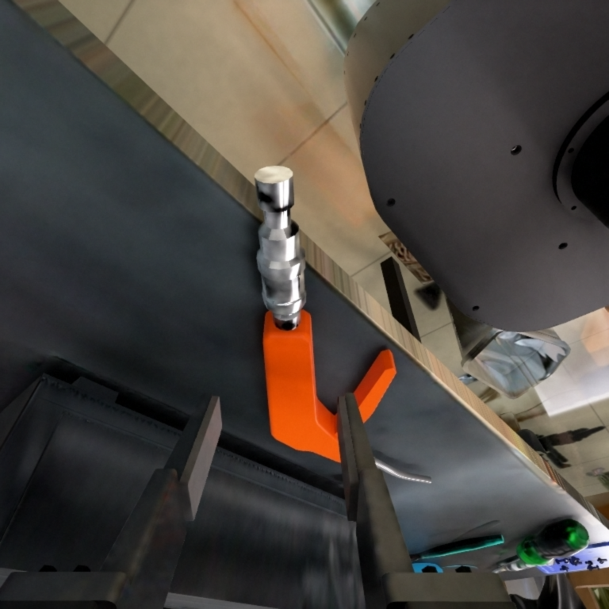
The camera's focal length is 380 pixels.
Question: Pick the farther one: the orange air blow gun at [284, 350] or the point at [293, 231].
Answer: The orange air blow gun at [284, 350], by depth.

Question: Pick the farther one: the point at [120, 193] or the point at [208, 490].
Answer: The point at [208, 490], by depth.

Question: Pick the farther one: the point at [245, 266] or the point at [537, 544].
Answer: The point at [537, 544], by depth.

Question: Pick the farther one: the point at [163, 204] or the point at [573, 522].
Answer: The point at [573, 522], by depth.

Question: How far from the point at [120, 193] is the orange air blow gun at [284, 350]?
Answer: Around 97 millimeters.

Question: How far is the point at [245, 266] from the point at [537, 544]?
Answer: I'd say 521 millimeters.

